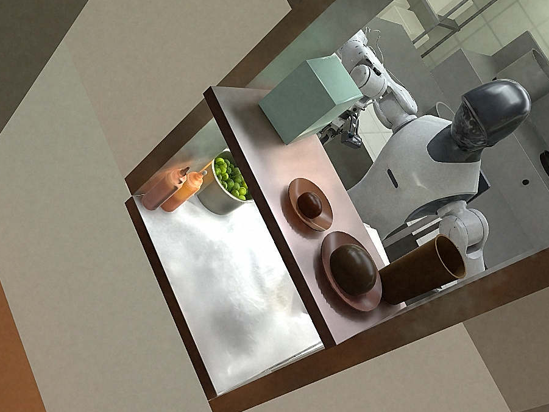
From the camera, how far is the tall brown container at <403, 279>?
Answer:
1.13 m, roughly.
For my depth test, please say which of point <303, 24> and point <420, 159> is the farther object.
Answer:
Point <420, 159> is deeper.
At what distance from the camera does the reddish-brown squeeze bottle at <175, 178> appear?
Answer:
1.42 m, roughly.
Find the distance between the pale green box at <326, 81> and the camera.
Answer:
It's roughly 1.14 m from the lens.
